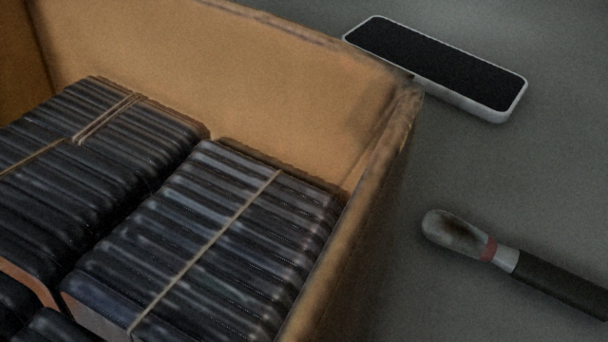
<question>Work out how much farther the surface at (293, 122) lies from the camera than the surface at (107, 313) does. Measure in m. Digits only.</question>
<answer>0.053</answer>
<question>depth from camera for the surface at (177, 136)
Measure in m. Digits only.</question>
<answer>0.235</answer>
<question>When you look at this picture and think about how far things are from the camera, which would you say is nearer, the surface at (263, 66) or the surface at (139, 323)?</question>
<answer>surface at (139, 323)</answer>
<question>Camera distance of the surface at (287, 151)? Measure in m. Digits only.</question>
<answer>0.231</answer>
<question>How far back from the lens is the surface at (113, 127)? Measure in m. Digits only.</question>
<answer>0.233</answer>
